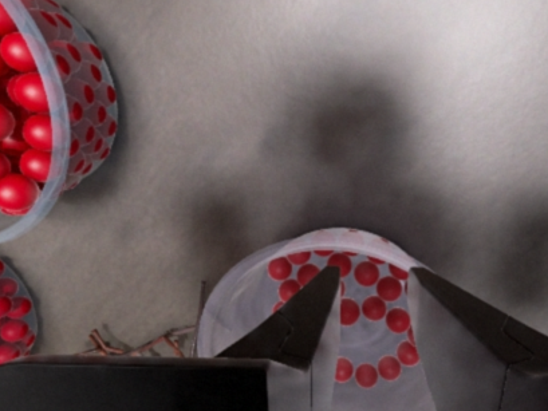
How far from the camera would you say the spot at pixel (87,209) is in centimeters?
22.3 centimeters
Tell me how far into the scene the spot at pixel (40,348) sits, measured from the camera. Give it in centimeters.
26.9 centimeters
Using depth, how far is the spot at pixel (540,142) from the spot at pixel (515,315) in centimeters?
8.9 centimeters
